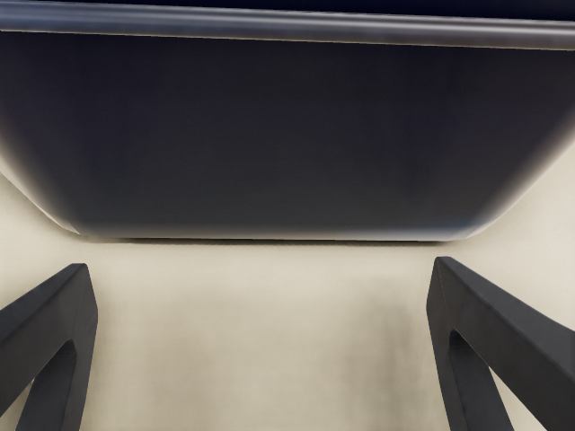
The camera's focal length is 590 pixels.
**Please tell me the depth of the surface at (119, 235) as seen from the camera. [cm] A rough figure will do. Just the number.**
13

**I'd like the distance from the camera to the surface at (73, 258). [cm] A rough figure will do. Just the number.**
13

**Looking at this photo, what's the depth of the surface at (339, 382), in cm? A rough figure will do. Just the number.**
13

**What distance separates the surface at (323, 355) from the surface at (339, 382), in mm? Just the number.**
7

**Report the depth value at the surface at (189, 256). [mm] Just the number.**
135

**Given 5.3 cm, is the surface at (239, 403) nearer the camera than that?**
no

